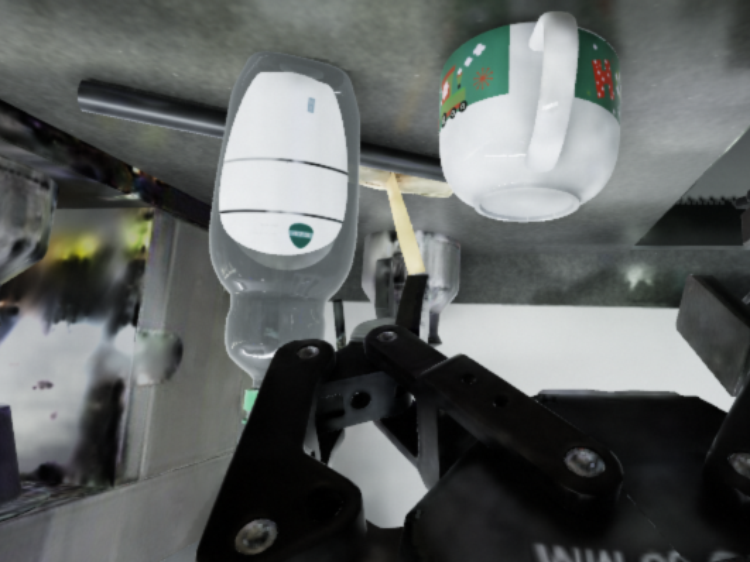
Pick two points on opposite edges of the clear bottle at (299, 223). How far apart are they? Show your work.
True size ≈ 8.9 cm
Opposite edges: (210, 212), (357, 231)
Size in the image = √((357 − 210)² + (231 − 212)²) = 148 px
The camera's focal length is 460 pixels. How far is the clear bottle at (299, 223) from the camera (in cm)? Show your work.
Depth = focal length × true size / size in the image = 460 × 8.9 / 148 = 27.7 cm
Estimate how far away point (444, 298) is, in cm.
73.5
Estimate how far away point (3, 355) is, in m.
0.54
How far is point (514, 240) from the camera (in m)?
0.75
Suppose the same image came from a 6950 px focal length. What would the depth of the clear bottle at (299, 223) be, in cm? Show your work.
Depth = focal length × true size / size in the image = 6950 × 8.9 / 148 = 417.9 cm
